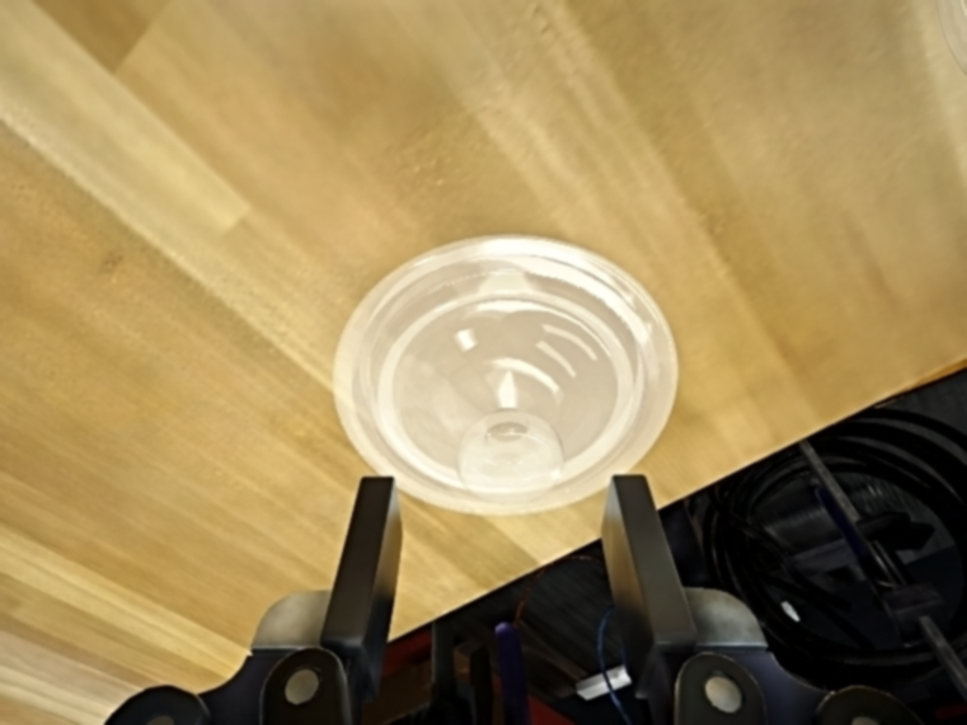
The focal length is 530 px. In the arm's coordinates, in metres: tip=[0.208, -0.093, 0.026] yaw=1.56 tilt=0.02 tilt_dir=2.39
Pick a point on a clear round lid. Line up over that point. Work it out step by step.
Clear round lid: pixel (553, 360)
Going straight down, the gripper lands at: (500, 486)
Offset right in the image ≈ 0.013 m
Offset up in the image ≈ 0.024 m
Image right, in the arm's axes = (cos(yaw), sin(yaw)) = (cos(1.56), sin(1.56)) = (0.011, 1.000)
Image up, in the arm's axes = (-sin(yaw), cos(yaw)) = (-1.000, 0.011)
Move = offset right * image right + offset up * image up = 0.013 * (0.011, 1.000) + 0.024 * (-1.000, 0.011) = (-0.024, 0.013) m
Goal = tip + move = (0.208, -0.093) + (-0.024, 0.013) = (0.184, -0.080) m
Distance to move = sqrt((-0.024)^2 + 0.013^2) = 0.027 m
Lined up before the move (within 0.02 m)? 0.027 >= 0.02, so no
